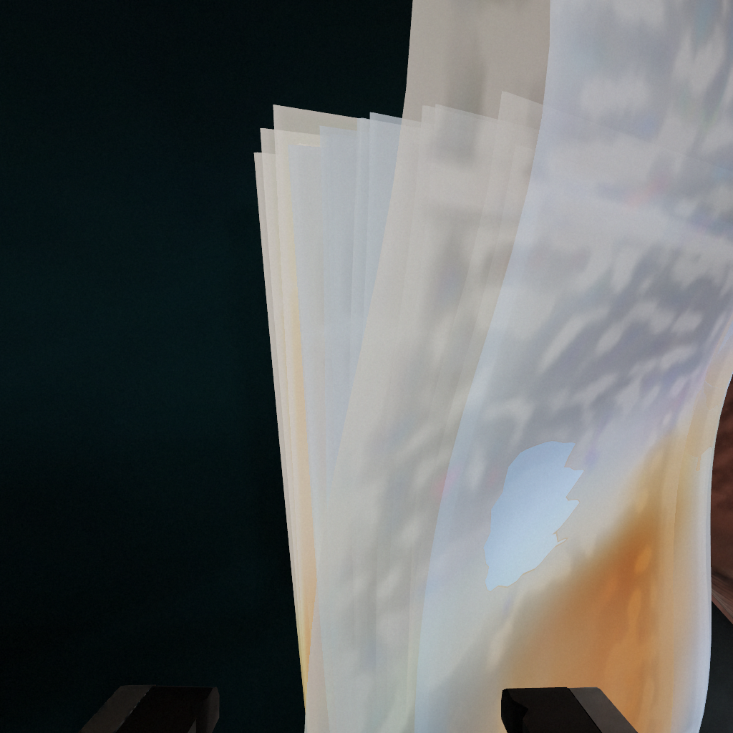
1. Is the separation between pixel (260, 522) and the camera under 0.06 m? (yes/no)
No.
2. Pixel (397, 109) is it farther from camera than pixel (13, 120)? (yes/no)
Yes.
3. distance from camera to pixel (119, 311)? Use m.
Approx. 0.089 m.
